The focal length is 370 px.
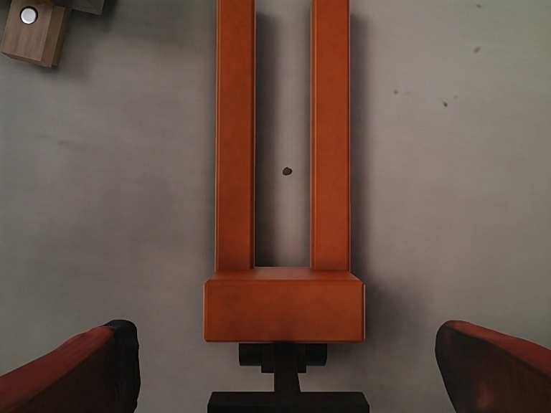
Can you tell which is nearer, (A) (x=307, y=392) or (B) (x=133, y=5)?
(A) (x=307, y=392)

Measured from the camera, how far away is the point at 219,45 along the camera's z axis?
15.5 centimetres

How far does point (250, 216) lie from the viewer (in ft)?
0.505

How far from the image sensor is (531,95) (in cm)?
16.9

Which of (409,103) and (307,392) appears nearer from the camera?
(307,392)

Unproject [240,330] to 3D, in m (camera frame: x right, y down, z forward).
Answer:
(-0.012, 0.042, 0.127)

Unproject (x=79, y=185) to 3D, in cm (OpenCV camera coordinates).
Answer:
(-8.7, -0.9, 16.7)

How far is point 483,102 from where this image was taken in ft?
0.553

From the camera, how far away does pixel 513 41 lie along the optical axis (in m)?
0.169

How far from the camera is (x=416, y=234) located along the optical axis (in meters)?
0.167

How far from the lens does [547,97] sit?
0.169m

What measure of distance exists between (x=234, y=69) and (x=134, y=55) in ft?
0.163

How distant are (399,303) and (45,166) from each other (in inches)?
6.65

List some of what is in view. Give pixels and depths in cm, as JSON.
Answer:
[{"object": "pallet jack", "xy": [260, 315], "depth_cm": 12.7}]

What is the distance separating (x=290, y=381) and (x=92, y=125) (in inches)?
5.36

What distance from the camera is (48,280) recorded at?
0.543ft

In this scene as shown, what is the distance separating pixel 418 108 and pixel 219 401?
5.61 inches
